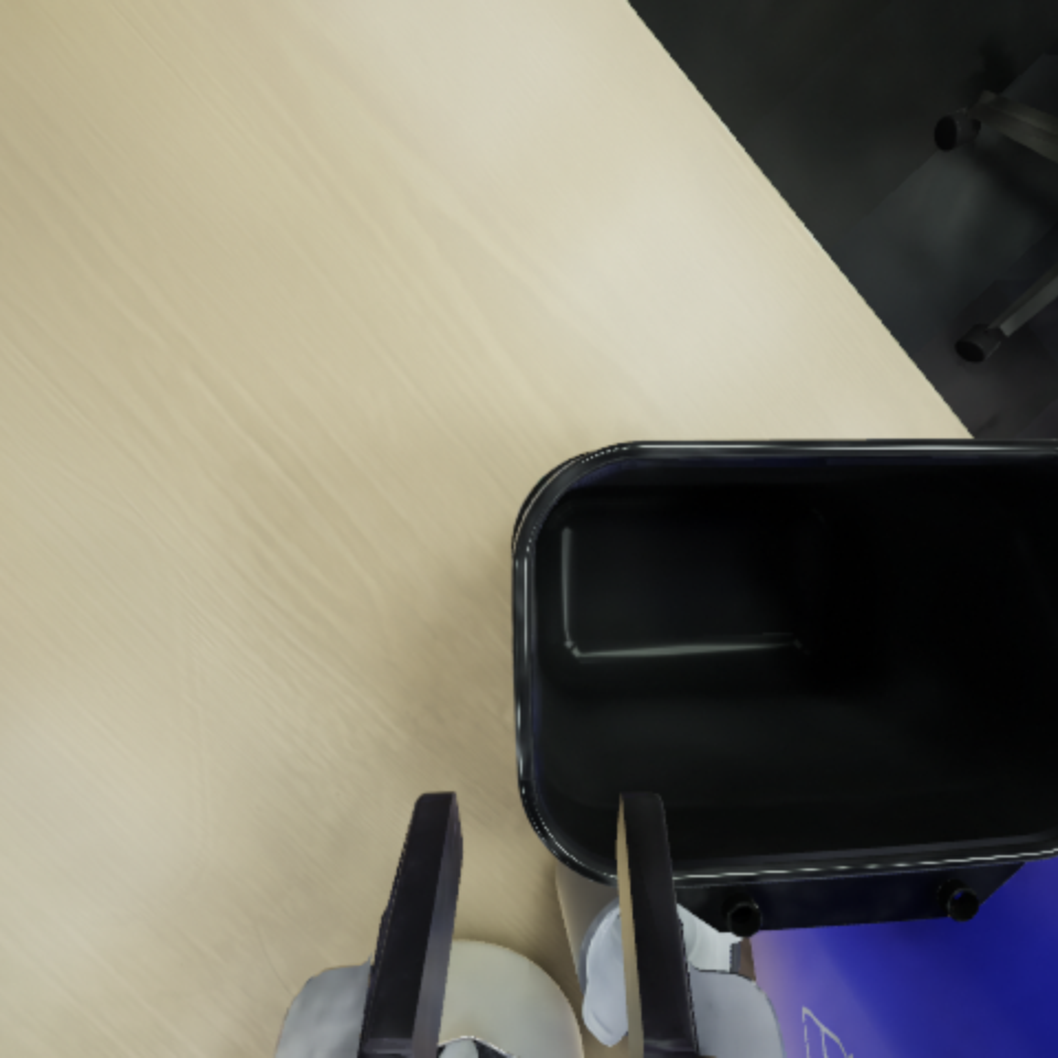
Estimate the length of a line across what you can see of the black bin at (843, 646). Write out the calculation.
Actual span ≈ 14.2 cm
Edges: (834, 439), (834, 925)
Apparent span = 925 - 439 = 486 px
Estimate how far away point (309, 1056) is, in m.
0.079
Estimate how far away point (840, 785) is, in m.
0.223
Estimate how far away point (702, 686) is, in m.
0.322
